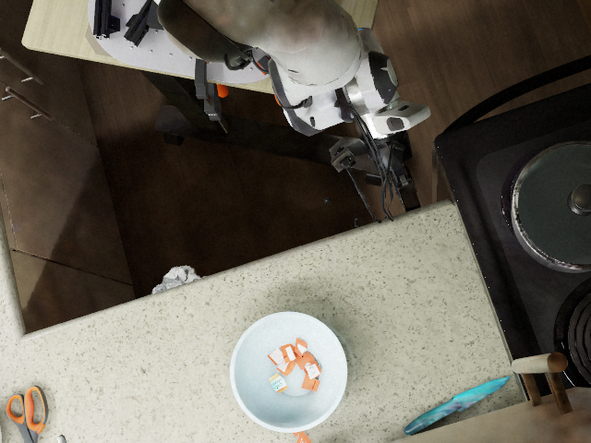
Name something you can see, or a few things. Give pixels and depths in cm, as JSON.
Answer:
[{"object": "black curved bar", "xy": [538, 83], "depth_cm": 138.5}, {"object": "cabinet door", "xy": [72, 197], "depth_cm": 197.0}, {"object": "light blue bowl", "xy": [251, 384], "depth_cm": 131.3}, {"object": "scissors", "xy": [31, 429], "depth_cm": 137.9}, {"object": "teal knife", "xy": [418, 425], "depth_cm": 128.1}]

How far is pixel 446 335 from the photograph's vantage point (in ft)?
4.309

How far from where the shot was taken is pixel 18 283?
1.541 m

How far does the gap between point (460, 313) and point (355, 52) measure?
0.504m

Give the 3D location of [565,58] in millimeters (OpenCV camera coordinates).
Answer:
(741, -447, 2239)

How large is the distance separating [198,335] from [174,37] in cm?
60.7

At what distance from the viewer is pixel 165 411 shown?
1362 millimetres

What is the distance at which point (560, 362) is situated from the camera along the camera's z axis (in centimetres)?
48.2

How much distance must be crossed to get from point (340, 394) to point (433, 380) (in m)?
0.165

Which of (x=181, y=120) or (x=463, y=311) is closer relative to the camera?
(x=463, y=311)

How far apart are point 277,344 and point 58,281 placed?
0.622m

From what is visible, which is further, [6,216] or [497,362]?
[6,216]

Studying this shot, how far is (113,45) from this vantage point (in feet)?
5.080

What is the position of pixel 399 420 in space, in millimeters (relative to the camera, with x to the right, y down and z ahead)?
(166, 318, 1300)

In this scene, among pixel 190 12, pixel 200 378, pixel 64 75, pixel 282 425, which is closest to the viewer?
pixel 190 12

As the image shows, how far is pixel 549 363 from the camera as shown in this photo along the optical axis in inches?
18.99

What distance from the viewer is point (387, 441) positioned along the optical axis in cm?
129.7

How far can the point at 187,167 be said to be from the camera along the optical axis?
2.354m
